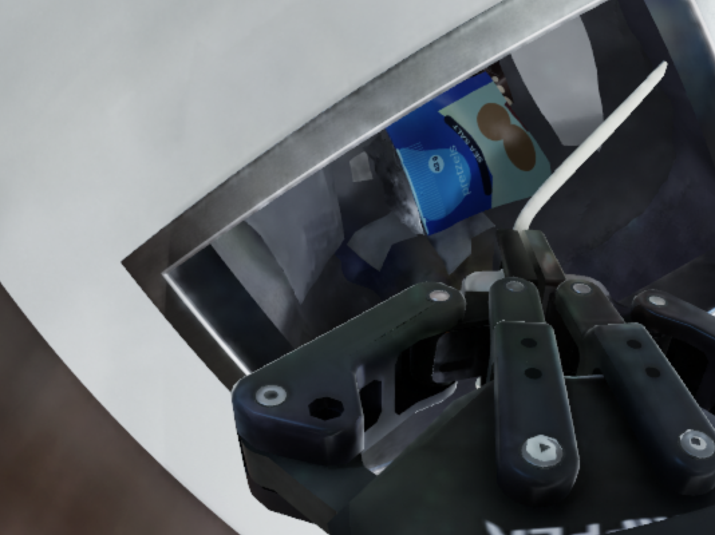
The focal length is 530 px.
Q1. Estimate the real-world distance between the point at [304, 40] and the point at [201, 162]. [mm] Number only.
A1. 67

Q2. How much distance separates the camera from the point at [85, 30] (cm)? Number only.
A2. 19.3

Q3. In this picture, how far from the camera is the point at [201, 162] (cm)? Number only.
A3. 21.3

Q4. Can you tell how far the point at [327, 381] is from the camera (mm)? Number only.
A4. 91

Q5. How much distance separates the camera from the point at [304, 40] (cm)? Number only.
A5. 18.6

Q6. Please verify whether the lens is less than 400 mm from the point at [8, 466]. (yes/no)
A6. yes

